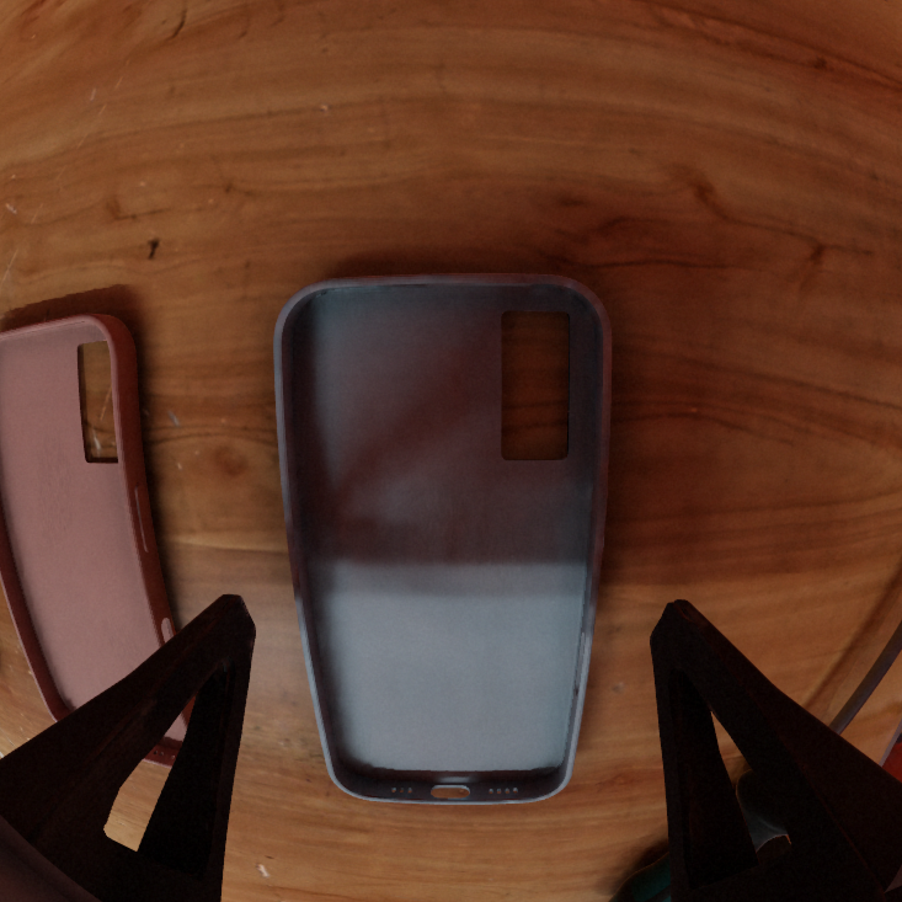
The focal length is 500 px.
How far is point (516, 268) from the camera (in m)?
0.110
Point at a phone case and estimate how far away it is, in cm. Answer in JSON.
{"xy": [473, 682], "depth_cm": 12.8}
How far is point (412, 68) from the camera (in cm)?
10.0
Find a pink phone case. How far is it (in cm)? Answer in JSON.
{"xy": [94, 540], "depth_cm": 12.2}
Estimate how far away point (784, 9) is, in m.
0.091
